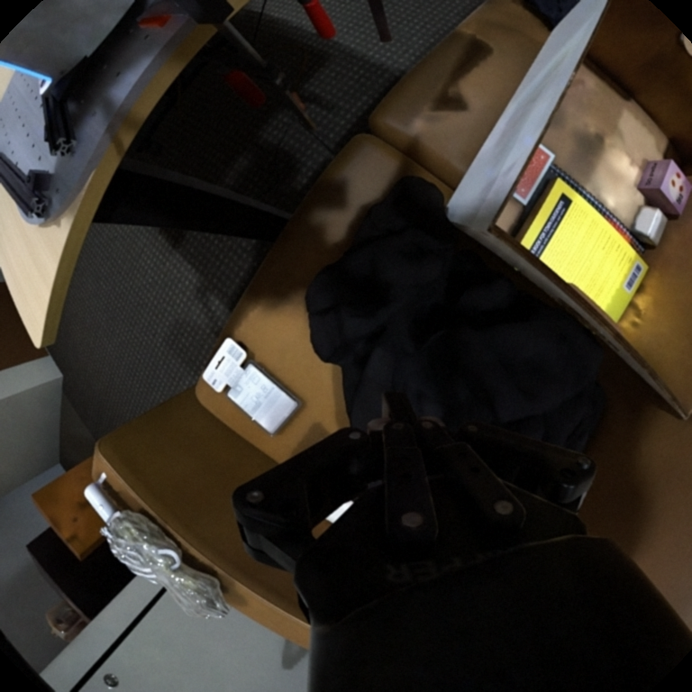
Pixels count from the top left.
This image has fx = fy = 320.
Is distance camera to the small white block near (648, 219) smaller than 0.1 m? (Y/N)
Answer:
N
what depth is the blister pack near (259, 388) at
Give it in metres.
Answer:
0.517
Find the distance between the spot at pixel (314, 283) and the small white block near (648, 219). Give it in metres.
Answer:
0.508
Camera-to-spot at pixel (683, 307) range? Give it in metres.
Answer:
0.235
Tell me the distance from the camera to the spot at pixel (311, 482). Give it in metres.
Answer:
0.096
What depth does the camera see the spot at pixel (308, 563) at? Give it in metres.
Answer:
0.063
